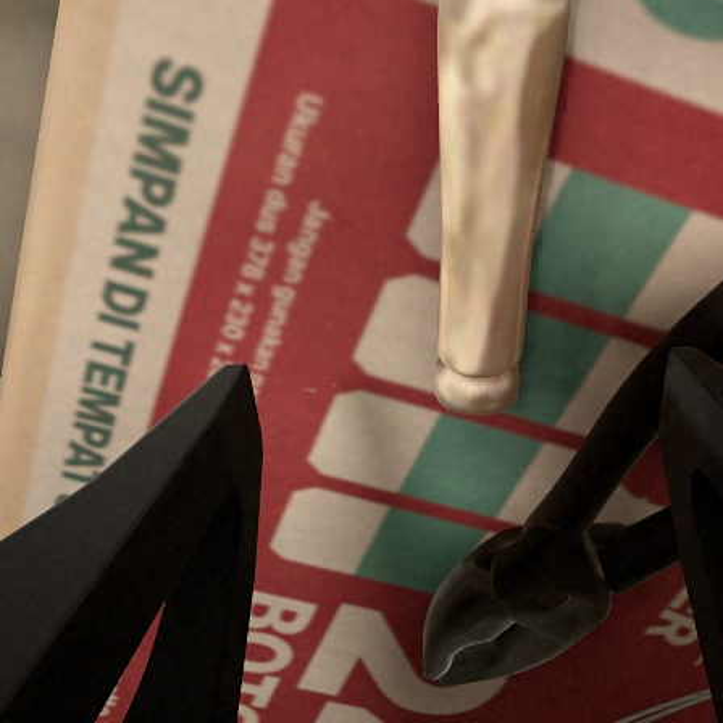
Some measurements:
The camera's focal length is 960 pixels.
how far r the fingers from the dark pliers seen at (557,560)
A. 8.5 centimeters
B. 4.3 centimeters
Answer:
A
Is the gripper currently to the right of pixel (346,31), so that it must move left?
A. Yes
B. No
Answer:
A
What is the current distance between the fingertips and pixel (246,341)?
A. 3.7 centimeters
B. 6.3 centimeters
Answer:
B
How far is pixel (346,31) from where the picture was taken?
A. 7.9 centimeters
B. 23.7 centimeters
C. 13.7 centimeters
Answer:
C
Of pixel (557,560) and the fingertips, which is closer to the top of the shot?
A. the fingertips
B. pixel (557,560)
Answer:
A
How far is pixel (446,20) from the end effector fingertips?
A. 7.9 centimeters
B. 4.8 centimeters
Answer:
B
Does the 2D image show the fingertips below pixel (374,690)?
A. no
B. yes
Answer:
A
